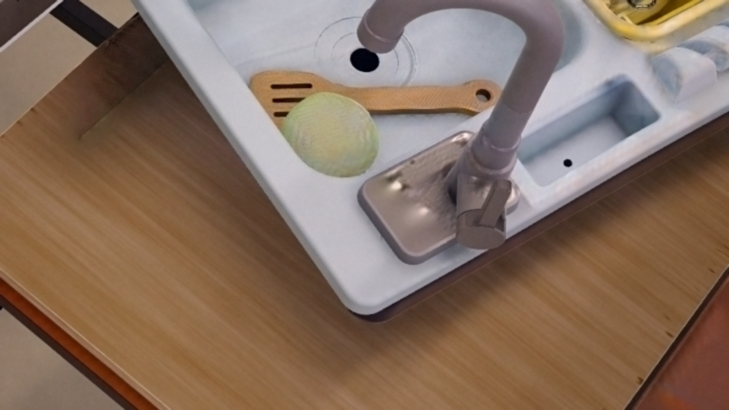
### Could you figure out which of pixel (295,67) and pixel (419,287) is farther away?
Pixel (295,67)

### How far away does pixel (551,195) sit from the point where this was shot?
31.1 inches

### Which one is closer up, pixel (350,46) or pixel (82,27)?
Pixel (350,46)

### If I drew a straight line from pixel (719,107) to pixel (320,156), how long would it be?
9.5 inches

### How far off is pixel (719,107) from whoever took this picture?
33.1 inches

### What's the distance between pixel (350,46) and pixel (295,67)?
1.6 inches

